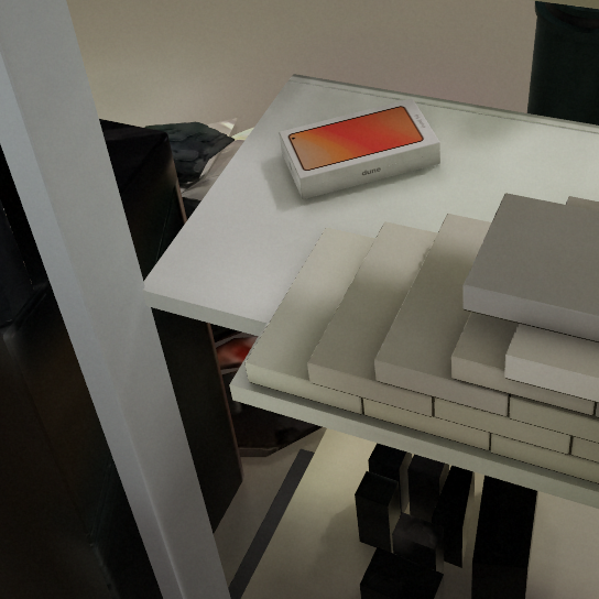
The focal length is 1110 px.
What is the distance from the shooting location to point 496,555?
4.598 feet

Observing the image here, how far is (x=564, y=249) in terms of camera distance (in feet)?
2.672

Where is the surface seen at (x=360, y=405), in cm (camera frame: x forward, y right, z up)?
(91.4, 5.0, -8.6)

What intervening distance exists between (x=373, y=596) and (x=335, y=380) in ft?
1.987

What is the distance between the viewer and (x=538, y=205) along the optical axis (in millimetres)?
849

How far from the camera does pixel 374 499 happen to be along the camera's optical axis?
1.459 meters

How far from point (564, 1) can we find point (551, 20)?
35.99 inches

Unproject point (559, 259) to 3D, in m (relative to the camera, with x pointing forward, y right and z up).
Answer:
(0.808, 0.188, 0.029)

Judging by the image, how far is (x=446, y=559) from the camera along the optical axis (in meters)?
1.512

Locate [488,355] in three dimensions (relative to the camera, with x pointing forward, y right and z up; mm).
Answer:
(821, 138, -40)

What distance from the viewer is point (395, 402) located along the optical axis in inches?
34.93

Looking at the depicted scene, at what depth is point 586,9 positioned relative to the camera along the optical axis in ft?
4.623

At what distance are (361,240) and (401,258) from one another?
0.068 meters

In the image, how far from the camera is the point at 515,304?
79.1 cm

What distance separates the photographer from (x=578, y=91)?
1.484 metres
